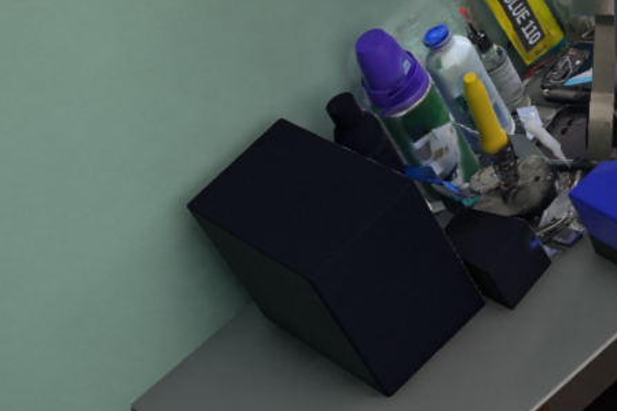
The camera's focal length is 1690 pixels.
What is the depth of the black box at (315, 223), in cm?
175.7
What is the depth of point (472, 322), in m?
1.680
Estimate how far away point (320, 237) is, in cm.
160.0
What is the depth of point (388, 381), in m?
1.656
